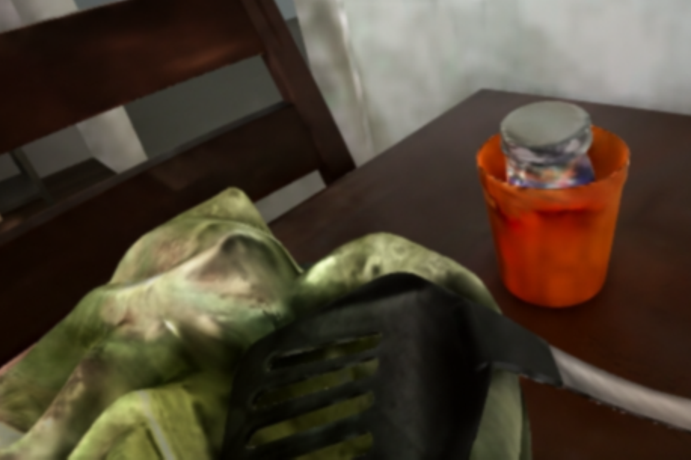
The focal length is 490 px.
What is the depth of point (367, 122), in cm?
83.3
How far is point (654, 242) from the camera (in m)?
0.310
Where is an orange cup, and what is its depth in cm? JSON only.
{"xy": [562, 242], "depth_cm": 24.6}
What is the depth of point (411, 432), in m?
0.126
